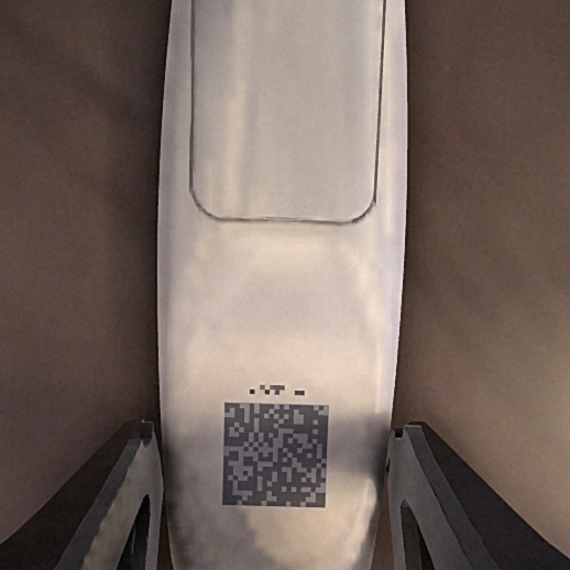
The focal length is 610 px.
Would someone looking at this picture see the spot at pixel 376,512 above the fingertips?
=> No.
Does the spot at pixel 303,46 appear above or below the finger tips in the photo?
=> The spot at pixel 303,46 appears above the finger tips in the photo.
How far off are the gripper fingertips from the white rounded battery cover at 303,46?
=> The white rounded battery cover at 303,46 lies roughly 6.1cm from the fingertips.
